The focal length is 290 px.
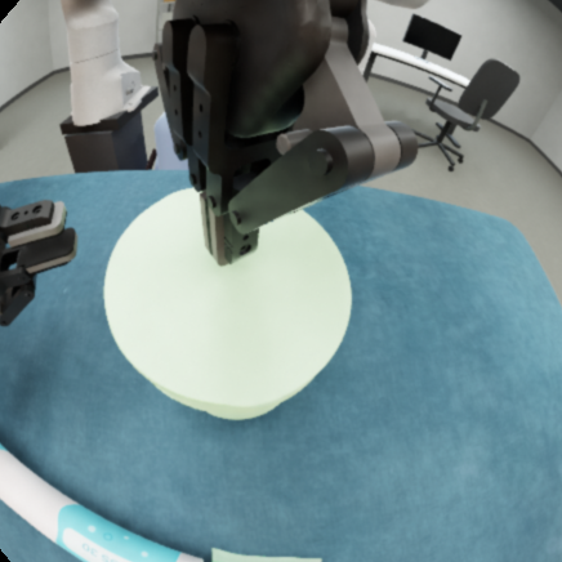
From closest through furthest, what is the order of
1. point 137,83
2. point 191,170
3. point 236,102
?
point 236,102 → point 191,170 → point 137,83

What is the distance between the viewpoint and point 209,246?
137 mm

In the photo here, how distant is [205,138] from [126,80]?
0.650 meters

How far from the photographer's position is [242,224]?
0.298 ft

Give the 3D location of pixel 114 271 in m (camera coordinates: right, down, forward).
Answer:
(-0.091, -0.005, 0.140)

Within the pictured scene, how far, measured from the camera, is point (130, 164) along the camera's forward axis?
0.610m

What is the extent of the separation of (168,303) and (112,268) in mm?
39

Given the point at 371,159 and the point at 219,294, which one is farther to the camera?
the point at 219,294

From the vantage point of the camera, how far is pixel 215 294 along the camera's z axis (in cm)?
14.7

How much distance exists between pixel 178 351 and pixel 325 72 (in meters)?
0.122

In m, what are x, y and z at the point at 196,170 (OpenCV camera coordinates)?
(-0.034, -0.042, 0.105)

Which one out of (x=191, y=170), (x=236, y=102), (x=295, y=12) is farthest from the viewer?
(x=191, y=170)

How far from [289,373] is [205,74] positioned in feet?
0.400

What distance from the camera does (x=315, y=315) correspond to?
15.2 cm

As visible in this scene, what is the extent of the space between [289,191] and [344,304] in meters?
0.108

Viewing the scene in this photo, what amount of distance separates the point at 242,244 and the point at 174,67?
3.06 inches

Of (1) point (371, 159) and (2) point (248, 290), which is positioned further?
(2) point (248, 290)

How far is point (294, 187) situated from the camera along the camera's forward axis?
6.0cm

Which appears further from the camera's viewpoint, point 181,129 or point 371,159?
point 181,129

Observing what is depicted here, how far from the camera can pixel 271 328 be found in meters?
0.143

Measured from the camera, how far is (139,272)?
0.469 ft

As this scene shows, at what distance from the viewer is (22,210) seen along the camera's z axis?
4.64 inches

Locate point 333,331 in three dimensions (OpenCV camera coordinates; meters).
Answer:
(0.027, 0.027, 0.149)
